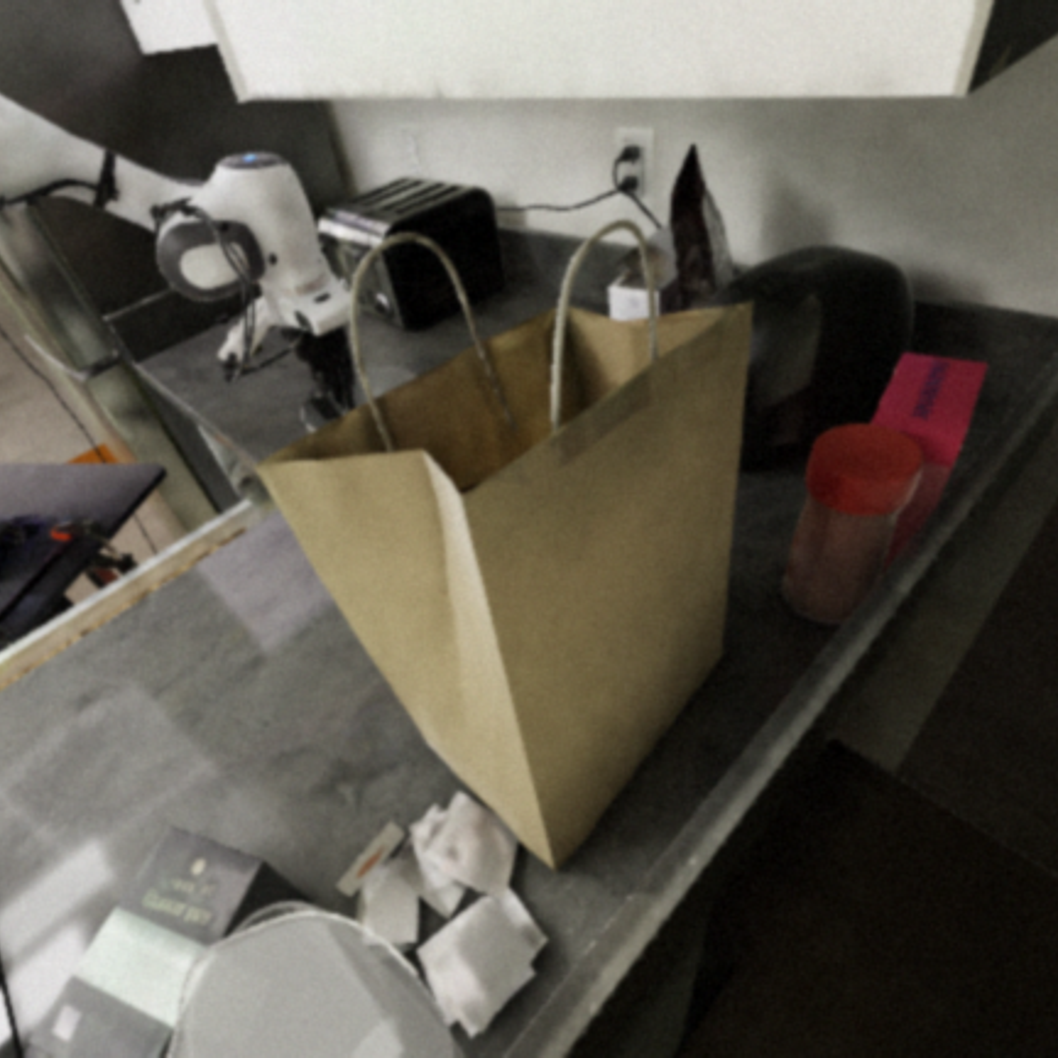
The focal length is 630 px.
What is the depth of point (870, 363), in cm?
67.1
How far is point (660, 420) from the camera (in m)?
0.346
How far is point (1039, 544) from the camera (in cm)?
159.2
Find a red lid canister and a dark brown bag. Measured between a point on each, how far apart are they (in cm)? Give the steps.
Red lid canister: pixel (858, 522), depth ≈ 48.1 cm
Dark brown bag: pixel (699, 209), depth ≈ 71.7 cm
Difference across the image ≈ 36.3 cm
Depth difference = 71.7 − 48.1 = 23.6 cm
Straight-line distance = √(difference across the image² + depth difference²) = √(36.3² + 23.6²) = 43.3 cm
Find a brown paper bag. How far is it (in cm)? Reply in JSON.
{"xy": [608, 483], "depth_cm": 33.7}
